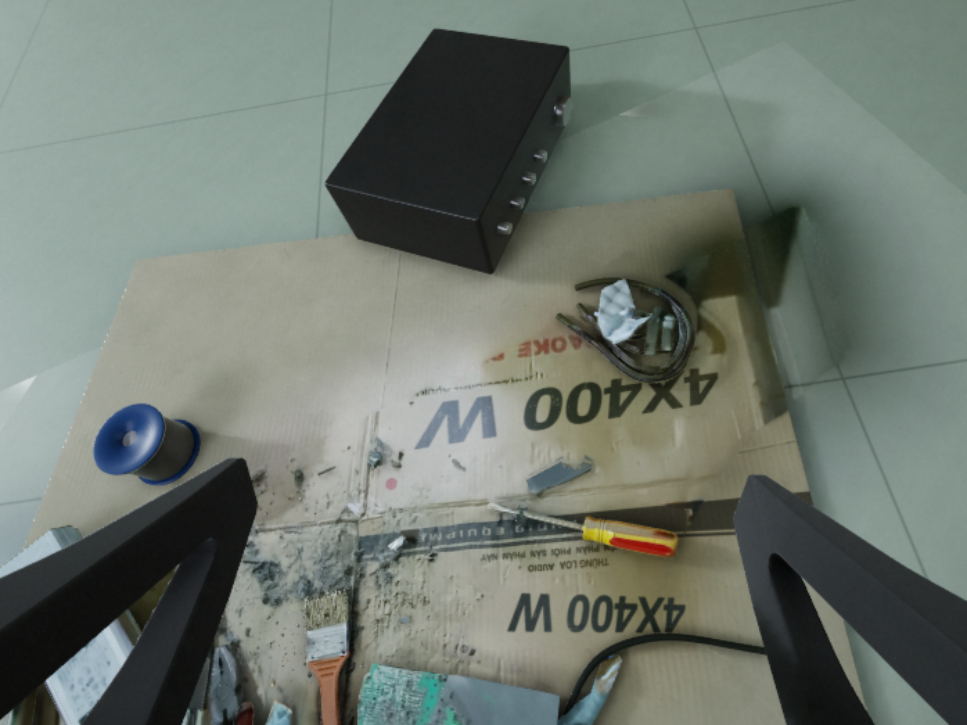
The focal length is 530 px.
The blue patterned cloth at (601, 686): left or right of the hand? right
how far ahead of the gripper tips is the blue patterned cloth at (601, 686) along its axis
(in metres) 0.161m
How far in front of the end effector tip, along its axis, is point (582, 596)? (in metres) 0.227m
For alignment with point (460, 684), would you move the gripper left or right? left
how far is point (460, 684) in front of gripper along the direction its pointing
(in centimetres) 16.6cm
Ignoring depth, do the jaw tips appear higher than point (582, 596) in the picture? yes
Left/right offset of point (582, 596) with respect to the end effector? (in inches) right 2.5in
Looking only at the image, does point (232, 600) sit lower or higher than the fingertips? lower
